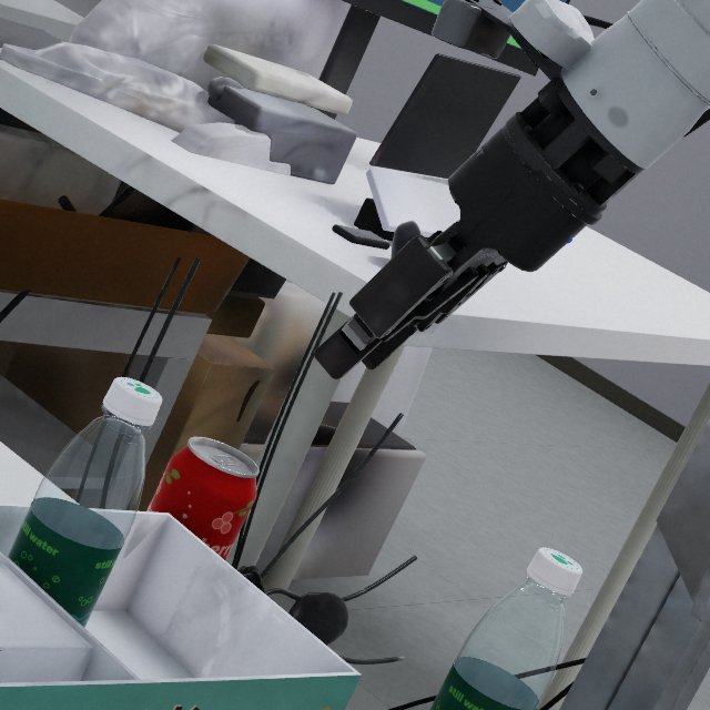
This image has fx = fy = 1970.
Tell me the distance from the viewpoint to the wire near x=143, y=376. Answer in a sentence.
It's roughly 1.80m from the lens.
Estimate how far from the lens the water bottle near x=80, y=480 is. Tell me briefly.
1.15m.
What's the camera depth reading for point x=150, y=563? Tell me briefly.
Roughly 1.33m from the viewpoint.
